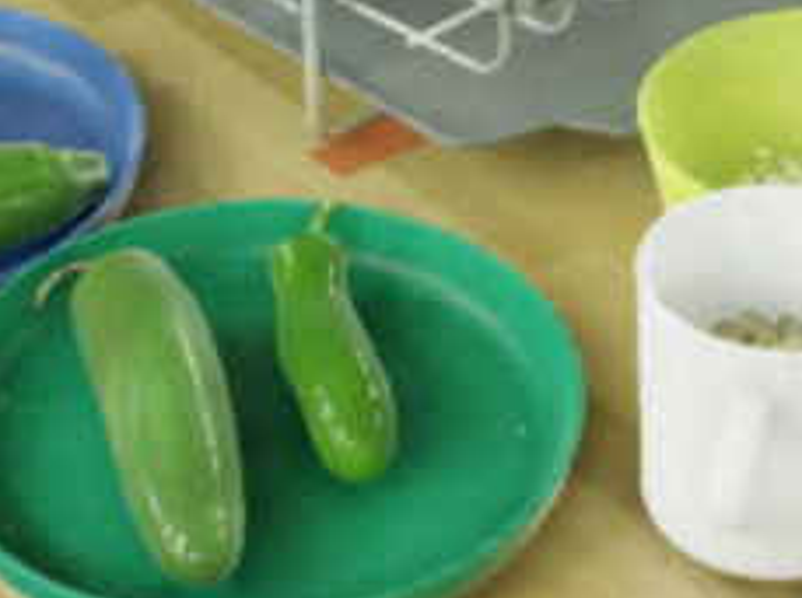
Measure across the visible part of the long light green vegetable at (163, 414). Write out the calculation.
Physical span ≈ 3.7 cm
Opposite edges: (108, 440), (227, 385)
Span in pixels = √((227 - 108)² + (440 - 385)²) = 131 px
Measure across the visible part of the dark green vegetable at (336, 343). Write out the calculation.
Physical span ≈ 2.6 cm
Opposite edges: (280, 359), (367, 335)
Span in pixels = √((367 - 280)² + (359 - 335)²) = 90 px
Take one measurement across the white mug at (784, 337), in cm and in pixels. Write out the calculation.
Physical span ≈ 10.4 cm
Opposite edges: (784, 186), (784, 579)
Span in pixels = 579 - 186 = 393 px
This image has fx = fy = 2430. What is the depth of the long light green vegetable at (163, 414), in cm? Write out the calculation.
Distance = focal length × physical span / span in pixels = 2430 × 3.7 / 131 = 68.6 cm
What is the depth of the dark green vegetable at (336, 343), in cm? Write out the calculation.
Distance = focal length × physical span / span in pixels = 2430 × 2.6 / 90 = 70.2 cm
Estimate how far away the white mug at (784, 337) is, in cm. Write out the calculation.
Distance = focal length × physical span / span in pixels = 2430 × 10.4 / 393 = 64.3 cm
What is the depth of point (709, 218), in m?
0.649
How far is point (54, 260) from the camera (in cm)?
74.9
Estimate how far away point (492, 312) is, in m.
0.732
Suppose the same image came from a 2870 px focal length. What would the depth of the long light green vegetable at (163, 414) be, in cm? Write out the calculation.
Distance = focal length × physical span / span in pixels = 2870 × 3.7 / 131 = 81.1 cm
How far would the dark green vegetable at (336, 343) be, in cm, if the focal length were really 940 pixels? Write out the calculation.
Distance = focal length × physical span / span in pixels = 940 × 2.6 / 90 = 27.2 cm
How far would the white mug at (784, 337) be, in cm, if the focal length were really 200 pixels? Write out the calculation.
Distance = focal length × physical span / span in pixels = 200 × 10.4 / 393 = 5.3 cm
